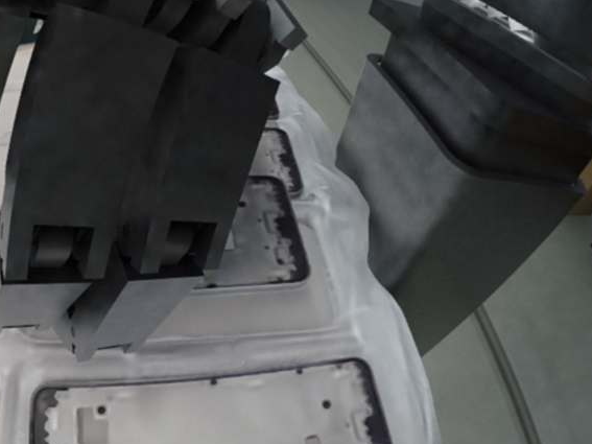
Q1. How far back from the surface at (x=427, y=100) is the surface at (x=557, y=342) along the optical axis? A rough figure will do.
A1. 50 in

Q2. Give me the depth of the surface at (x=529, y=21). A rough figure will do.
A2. 6 in

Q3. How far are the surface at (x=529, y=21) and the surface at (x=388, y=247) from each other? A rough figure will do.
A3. 6 in

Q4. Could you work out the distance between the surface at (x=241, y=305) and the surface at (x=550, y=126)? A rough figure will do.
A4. 7 in

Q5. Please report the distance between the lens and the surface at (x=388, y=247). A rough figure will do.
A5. 9 in

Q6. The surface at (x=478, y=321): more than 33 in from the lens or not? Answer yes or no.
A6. yes

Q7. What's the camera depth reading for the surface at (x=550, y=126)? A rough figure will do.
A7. 6 in

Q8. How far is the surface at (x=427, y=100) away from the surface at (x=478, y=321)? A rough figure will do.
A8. 59 in

